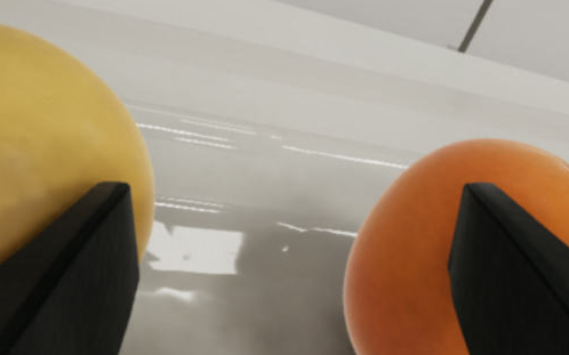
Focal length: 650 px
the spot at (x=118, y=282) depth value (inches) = 4
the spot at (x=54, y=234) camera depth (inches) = 4
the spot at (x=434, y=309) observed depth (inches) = 5
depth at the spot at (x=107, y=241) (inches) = 4
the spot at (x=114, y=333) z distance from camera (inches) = 4
